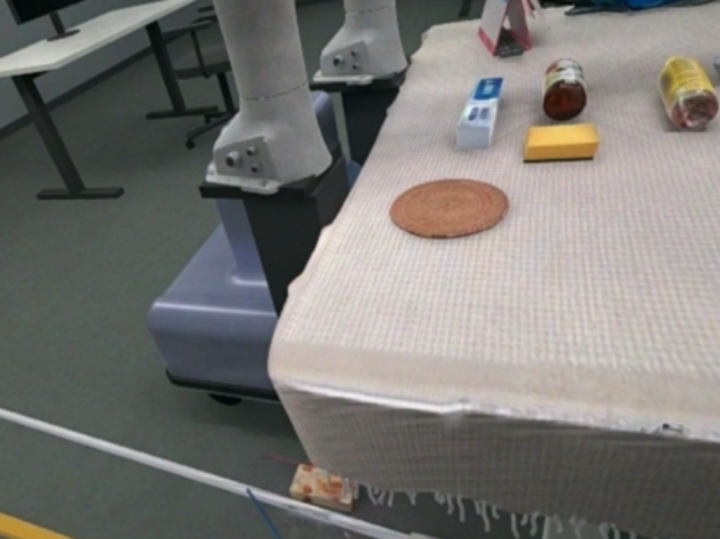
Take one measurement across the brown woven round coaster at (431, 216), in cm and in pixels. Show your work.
Real size ≈ 15.5 cm
Edge pixels: (389, 209), (508, 209)
Size in the image = 508 - 389 = 119 px
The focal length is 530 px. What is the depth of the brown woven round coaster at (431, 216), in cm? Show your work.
Depth = focal length · real size / size in the image = 530 · 15.5 / 119 = 69.0 cm
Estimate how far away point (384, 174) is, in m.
0.85
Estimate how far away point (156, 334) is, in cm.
130.2
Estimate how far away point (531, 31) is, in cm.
129.2
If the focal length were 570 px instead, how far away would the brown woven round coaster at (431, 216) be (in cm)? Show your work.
Depth = focal length · real size / size in the image = 570 · 15.5 / 119 = 74.2 cm
